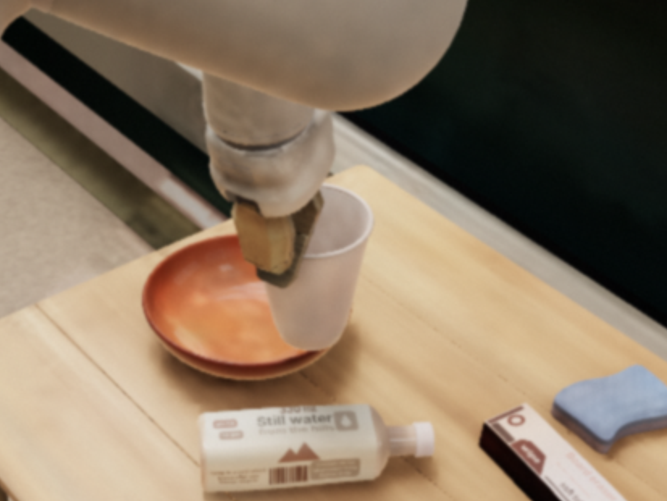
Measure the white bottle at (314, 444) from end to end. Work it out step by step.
True size ≈ 19.4 cm
Edge pixels: (198, 453), (416, 437)
Size in the image = √((416 − 198)² + (453 − 437)²) = 219 px
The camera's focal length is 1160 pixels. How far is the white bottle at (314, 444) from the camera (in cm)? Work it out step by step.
Depth = focal length × true size ÷ size in the image = 1160 × 19.4 ÷ 219 = 102.8 cm
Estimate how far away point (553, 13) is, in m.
1.28
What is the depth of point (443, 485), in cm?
104.2
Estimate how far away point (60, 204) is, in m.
2.10
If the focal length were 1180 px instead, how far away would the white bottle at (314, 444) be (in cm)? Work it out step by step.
Depth = focal length × true size ÷ size in the image = 1180 × 19.4 ÷ 219 = 104.5 cm
